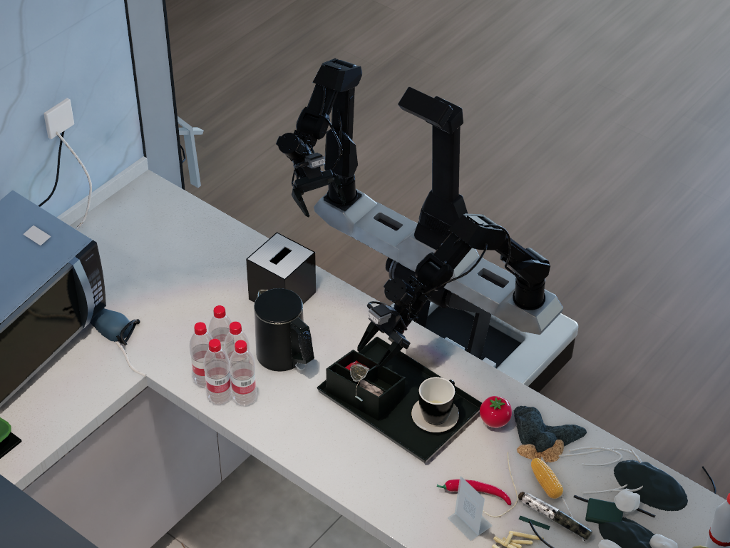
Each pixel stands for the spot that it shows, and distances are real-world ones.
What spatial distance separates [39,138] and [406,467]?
1323 mm

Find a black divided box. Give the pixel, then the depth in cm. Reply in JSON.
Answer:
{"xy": [371, 404], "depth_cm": 355.3}

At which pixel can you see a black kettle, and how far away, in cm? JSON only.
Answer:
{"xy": [277, 352], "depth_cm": 364.5}

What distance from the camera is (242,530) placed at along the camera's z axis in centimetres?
429.1

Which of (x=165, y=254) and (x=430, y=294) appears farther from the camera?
(x=165, y=254)

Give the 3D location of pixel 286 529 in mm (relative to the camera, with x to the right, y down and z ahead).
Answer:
(-233, 761, 4296)

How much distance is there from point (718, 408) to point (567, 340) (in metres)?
0.55

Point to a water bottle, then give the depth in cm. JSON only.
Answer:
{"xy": [241, 368], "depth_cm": 350.9}

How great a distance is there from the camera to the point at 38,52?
12.091ft

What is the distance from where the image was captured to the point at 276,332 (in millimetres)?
3595

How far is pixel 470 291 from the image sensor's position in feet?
13.22

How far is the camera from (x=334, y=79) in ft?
12.64

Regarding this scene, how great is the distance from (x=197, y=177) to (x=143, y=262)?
898mm

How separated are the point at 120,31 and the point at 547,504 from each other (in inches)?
67.06

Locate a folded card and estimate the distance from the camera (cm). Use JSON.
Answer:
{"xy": [471, 518], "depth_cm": 331.9}

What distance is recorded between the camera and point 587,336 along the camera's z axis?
4.87m

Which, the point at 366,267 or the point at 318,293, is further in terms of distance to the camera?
the point at 366,267

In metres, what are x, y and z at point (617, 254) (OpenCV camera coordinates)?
(0.906, -0.070, 5.158)

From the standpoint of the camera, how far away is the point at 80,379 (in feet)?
12.04

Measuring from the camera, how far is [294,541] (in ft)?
13.99
